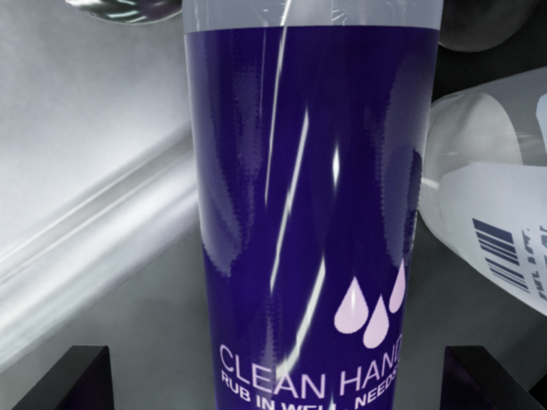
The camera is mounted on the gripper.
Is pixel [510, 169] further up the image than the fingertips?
Yes.
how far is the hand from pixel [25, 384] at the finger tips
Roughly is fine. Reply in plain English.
Measured from the fingertips, pixel [25, 384] is 3 inches away.
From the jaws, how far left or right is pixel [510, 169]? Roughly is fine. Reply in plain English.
The off-center distance of pixel [510, 169] from the gripper centerline is 2 inches right.
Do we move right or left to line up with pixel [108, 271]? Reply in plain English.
From the hand's current position, pixel [108, 271] is to the left.
